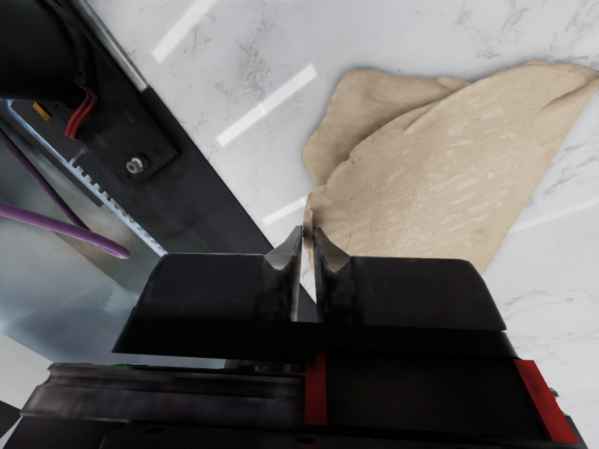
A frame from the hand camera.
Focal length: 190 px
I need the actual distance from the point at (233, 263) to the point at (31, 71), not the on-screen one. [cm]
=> 19.8 centimeters.
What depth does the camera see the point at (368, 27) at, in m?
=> 0.127 meters.
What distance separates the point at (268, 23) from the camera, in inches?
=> 5.1 inches.
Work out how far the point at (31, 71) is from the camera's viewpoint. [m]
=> 0.117 meters.
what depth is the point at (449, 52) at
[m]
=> 0.128 meters.
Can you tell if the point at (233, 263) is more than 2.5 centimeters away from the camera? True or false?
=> True.
